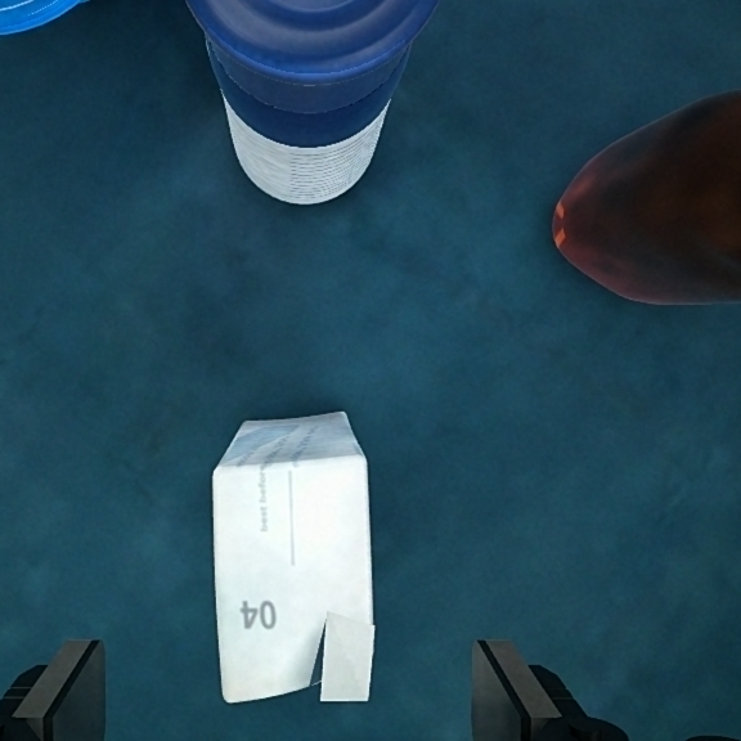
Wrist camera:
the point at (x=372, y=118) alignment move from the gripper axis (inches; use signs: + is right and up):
0.8, 4.8
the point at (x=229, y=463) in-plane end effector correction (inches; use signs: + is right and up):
-0.6, 1.4
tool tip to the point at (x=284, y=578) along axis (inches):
2.0
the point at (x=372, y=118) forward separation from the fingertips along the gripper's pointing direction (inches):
1.8
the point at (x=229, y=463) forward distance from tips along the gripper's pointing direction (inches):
2.2
